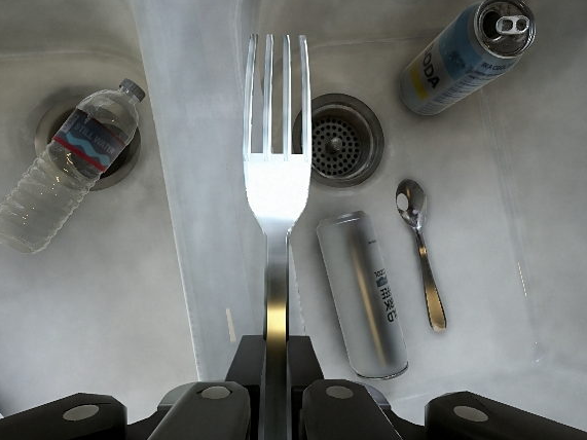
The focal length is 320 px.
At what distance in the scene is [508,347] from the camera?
390mm

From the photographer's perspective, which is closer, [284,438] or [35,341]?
[284,438]

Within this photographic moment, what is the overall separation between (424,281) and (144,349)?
32.4cm

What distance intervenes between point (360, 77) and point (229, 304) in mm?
327

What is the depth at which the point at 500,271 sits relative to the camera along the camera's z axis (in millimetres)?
397

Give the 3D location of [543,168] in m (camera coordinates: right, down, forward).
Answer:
(0.264, -0.055, 0.360)

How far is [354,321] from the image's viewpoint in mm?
307

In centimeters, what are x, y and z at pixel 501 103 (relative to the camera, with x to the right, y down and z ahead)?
(24.1, -13.7, 39.3)

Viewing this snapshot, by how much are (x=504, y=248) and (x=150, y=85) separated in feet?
1.364

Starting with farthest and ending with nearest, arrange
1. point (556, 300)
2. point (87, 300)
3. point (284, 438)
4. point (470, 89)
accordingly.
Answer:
point (556, 300), point (87, 300), point (470, 89), point (284, 438)

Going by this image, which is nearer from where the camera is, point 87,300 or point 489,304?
point 87,300

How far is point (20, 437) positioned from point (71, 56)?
44.6 cm

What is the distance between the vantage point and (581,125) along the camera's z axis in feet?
1.044

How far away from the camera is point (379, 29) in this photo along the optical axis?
14.35 inches

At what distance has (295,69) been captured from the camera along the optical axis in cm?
36.2

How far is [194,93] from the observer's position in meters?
0.147

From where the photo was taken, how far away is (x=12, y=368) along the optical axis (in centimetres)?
32.6

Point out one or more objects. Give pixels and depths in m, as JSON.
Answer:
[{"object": "utensil", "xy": [278, 202], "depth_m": 0.098}, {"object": "silver can", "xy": [357, 296], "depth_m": 0.304}, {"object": "metal spoon", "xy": [432, 299], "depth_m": 0.372}, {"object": "plastic bottle", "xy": [70, 177], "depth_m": 0.310}, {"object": "sink strainer", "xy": [345, 146], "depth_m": 0.399}, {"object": "aluminium can", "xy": [486, 51], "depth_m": 0.275}]
